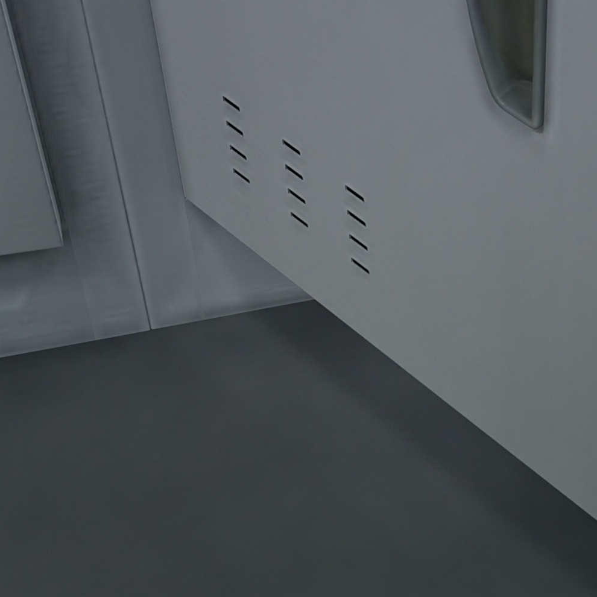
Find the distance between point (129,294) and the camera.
Around 834 millimetres

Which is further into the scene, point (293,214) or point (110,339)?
Point (110,339)

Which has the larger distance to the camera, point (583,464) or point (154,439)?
Point (154,439)

